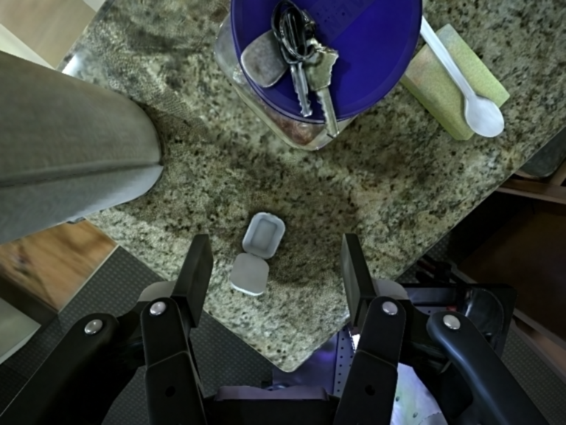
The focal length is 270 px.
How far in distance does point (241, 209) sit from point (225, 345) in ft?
4.637

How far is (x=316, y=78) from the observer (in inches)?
6.40

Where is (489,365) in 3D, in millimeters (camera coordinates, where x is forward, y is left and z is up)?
(77, -58, -43)

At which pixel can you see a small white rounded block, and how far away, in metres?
(259,229), 0.366 metres

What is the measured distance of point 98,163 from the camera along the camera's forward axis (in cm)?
22.1

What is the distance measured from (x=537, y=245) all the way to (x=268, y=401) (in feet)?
4.878

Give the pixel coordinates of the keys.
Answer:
[318, 67]

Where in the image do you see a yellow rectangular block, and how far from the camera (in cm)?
[426, 66], 30.9 cm

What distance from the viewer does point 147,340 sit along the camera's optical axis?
0.084m

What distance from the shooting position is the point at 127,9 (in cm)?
30.3

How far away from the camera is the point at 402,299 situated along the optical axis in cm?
10.2

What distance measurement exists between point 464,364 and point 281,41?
0.537ft

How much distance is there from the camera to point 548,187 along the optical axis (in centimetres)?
74.2

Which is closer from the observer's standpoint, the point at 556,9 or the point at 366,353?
the point at 366,353

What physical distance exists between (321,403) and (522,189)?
1.021m

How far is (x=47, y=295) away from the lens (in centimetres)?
141.6

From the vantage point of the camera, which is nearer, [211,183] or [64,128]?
[64,128]

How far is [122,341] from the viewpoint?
8.9 centimetres

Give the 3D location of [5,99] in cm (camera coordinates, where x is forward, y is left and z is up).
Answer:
(14.8, 15.0, 6.1)
